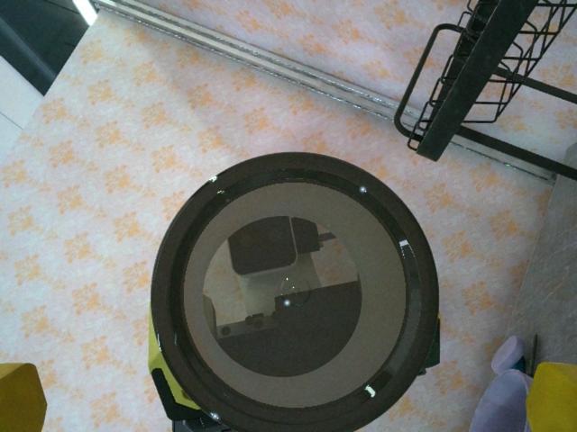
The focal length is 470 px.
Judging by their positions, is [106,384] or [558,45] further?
[106,384]

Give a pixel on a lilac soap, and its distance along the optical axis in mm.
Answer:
(509, 349), 610 mm

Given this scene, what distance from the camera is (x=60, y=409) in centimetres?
77.5

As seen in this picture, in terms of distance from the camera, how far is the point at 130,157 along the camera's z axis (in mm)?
884

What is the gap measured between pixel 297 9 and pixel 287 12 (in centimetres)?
2.4

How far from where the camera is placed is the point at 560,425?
81 millimetres

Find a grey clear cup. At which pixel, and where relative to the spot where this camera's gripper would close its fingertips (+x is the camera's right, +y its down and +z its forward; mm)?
(288, 277), offset (1, -19, 8)

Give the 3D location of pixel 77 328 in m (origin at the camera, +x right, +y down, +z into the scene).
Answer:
(-0.363, 0.193, 0.807)

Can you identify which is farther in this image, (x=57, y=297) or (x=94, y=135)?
(x=94, y=135)

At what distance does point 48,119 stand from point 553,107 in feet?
2.907

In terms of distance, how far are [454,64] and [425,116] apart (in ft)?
1.399

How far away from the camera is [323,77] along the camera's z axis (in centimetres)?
88.1

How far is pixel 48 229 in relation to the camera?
2.796 ft

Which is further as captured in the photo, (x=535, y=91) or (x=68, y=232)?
(x=68, y=232)

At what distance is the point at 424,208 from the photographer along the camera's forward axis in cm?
84.6

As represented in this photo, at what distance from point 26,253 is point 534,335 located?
0.828 m

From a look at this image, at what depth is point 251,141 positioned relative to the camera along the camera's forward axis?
2.911 feet

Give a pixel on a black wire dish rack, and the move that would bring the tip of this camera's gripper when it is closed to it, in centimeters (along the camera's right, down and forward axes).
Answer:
(493, 35), offset (12.1, -13.8, 18.3)

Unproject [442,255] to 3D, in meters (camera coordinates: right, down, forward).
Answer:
(0.269, 0.069, 0.823)

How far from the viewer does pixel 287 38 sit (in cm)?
84.5
